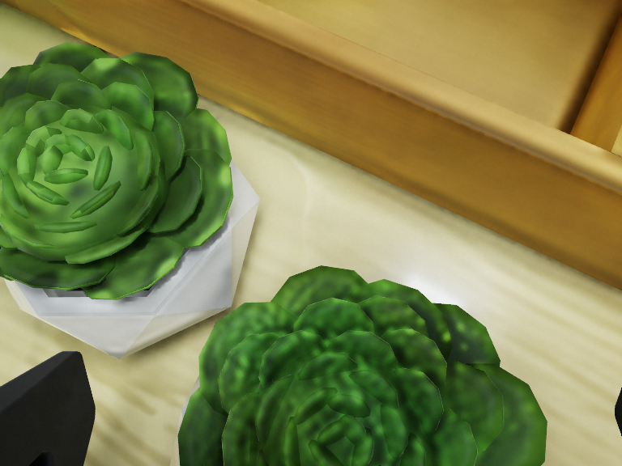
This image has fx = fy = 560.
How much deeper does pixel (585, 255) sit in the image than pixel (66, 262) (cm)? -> 2.8
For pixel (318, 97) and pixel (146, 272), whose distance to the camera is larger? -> pixel (318, 97)
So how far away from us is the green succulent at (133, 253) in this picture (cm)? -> 12.5
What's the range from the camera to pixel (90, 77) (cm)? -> 13.0
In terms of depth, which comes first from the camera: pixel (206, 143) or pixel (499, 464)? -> pixel (499, 464)
